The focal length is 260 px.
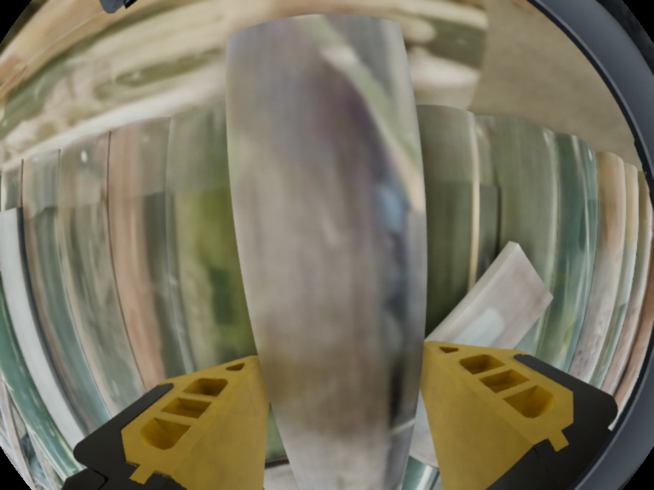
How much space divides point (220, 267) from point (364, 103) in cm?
8.0

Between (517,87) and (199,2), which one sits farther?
(517,87)

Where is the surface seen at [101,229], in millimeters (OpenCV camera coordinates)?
(-112, -8, 98)

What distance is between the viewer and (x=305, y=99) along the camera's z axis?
6.3 cm

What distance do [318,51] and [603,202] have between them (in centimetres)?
19.5

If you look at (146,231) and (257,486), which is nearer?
(257,486)

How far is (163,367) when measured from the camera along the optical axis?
4.25 inches

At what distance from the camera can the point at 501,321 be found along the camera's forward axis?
103 millimetres

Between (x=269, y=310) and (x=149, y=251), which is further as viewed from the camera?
(x=149, y=251)

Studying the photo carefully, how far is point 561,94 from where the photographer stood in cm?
7.8

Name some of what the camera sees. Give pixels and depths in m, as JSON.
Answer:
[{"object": "bamboo scrap", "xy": [481, 311], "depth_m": 0.102}, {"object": "pointed bamboo slat", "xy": [360, 211], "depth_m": 0.069}, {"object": "long pale strip", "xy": [55, 373], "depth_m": 0.101}]

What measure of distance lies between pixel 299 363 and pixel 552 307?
14.4cm

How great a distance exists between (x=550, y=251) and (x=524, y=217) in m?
0.030

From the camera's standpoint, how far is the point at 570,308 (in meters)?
0.111

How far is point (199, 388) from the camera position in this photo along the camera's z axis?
6.5 cm

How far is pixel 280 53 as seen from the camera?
0.060m

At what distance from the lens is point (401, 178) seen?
0.069 metres

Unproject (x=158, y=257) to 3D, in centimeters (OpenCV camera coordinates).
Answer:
(-7.5, 0.6, 10.2)
